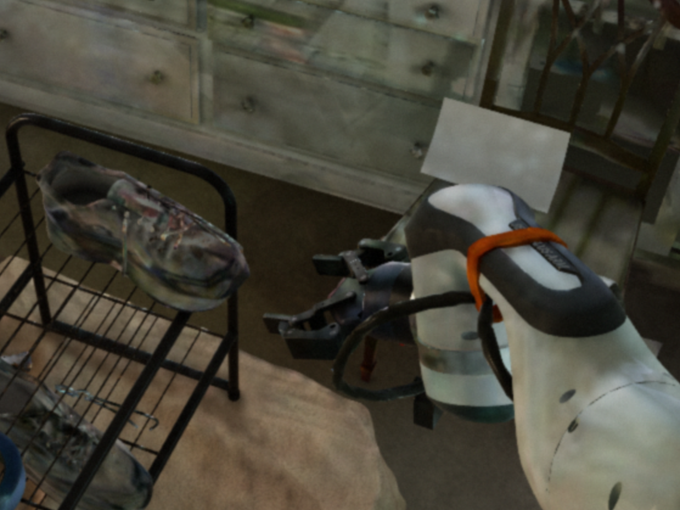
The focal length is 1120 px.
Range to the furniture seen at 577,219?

2.28 metres

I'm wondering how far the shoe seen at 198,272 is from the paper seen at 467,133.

1.32 metres

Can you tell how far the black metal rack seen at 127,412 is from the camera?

1.13 metres

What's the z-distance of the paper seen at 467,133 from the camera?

2.41 metres

